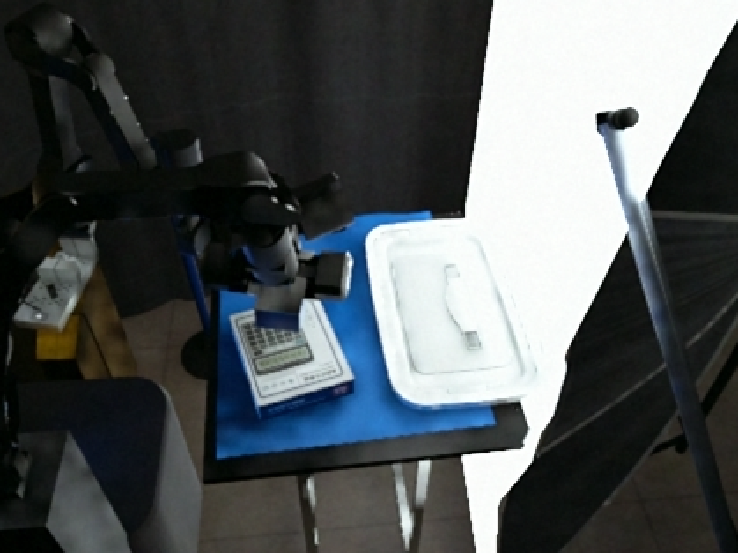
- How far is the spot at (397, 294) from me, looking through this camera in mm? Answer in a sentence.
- I'd estimate 1152 mm.
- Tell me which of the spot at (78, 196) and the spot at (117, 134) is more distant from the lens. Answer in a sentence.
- The spot at (117, 134) sits farther back.
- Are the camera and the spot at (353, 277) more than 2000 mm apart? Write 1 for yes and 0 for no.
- 0
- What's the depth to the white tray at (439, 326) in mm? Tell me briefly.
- Around 1101 mm.
